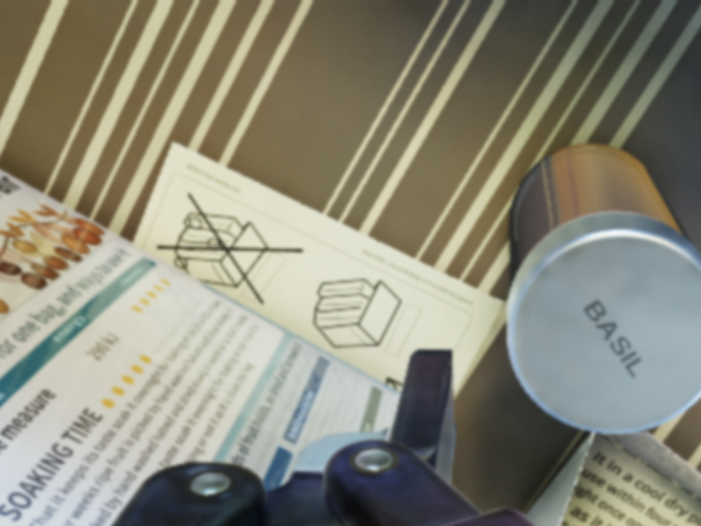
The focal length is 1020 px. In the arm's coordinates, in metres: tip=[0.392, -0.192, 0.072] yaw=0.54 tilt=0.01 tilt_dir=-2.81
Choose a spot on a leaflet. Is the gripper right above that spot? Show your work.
Leaflet: pixel (241, 223)
Spot straight below the gripper: (638, 332)
Offset right in the image: about -0.102 m
Offset up in the image: about -0.004 m
Image right, in the arm's axes = (cos(yaw), sin(yaw)) = (cos(0.54), sin(0.54)) = (0.858, 0.514)
Image up, in the arm's axes = (-sin(yaw), cos(yaw)) = (-0.514, 0.858)
Move = offset right * image right + offset up * image up = -0.102 * (0.858, 0.514) + (-0.004) * (-0.514, 0.858) = (-0.085, -0.056) m
Goal = tip + move = (0.392, -0.192) + (-0.085, -0.056) = (0.307, -0.248) m
Distance to move = sqrt((-0.085)^2 + (-0.056)^2) = 0.102 m
Lined up (within 0.02 m)? 0.102 >= 0.02, so no
